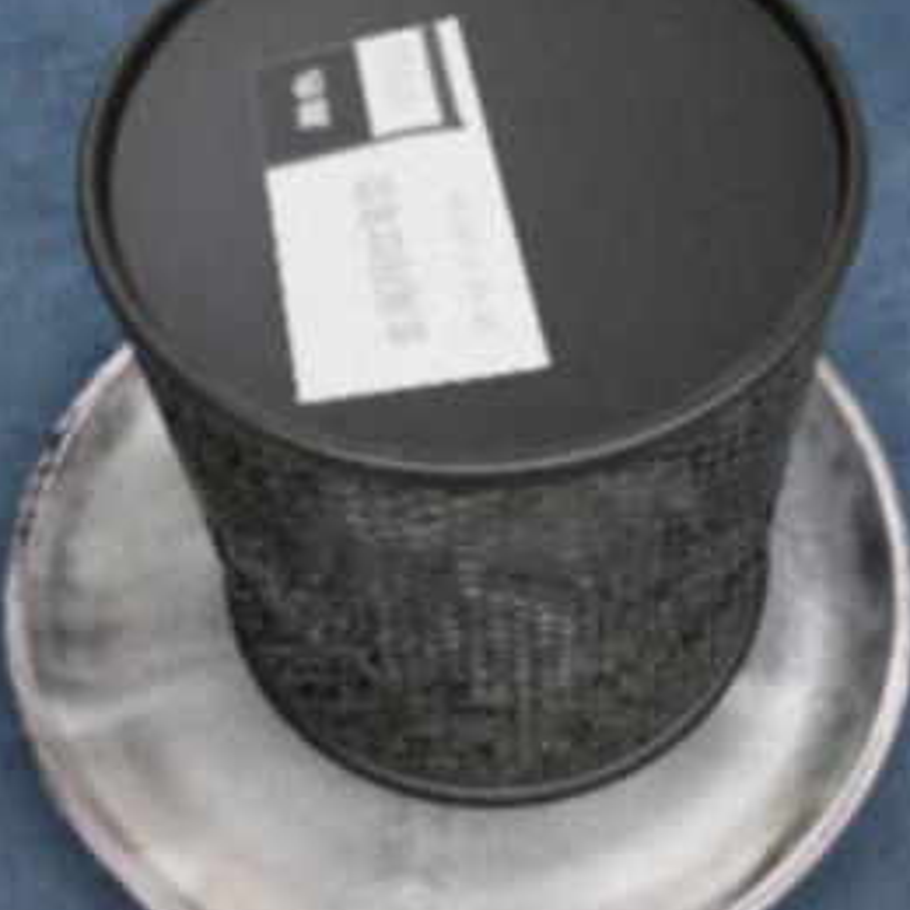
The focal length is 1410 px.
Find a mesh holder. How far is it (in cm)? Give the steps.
Position in the image: (603, 131)
Opposite edges: (175, 454), (867, 186)
Span in the image = √((867 − 175)² + (454 − 186)²) = 742 px
True span ≈ 7.7 cm
Depth = focal length × true span ÷ span in the image = 1410 × 7.7 ÷ 742 = 14.6 cm
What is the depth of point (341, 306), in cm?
13.8
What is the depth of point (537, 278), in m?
0.140
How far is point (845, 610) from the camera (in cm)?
22.1
